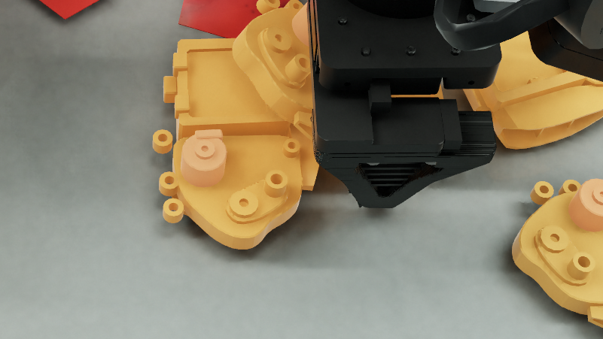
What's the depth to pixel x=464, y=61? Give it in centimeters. about 38.7 centimeters
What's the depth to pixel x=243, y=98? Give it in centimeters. about 46.6 centimeters
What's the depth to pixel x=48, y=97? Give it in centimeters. about 48.3 centimeters
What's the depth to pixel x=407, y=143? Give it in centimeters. about 39.1 centimeters
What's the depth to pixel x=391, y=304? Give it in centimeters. about 45.2 centimeters
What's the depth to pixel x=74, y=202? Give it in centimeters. about 45.7 centimeters
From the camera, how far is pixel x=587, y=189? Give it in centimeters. about 45.7 centimeters
